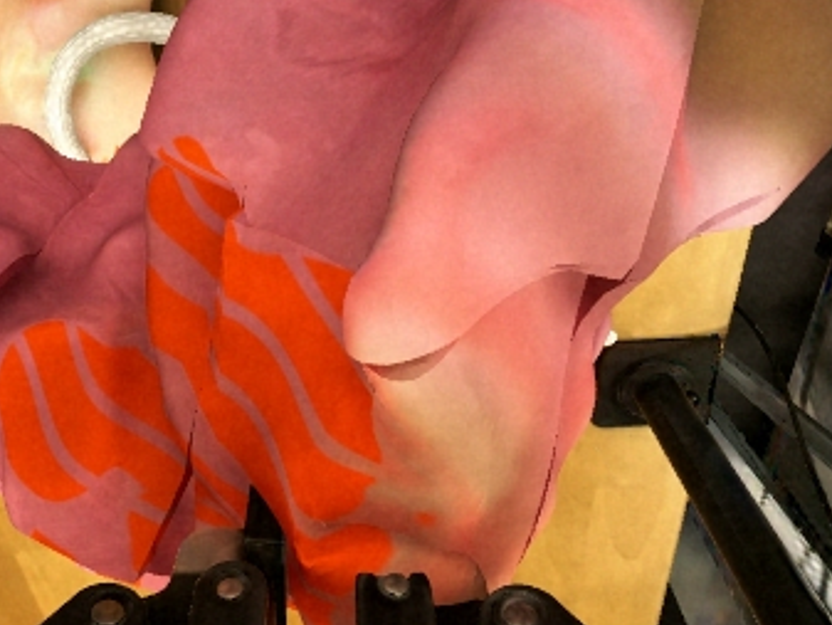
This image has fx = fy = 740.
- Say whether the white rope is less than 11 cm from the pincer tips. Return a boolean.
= false
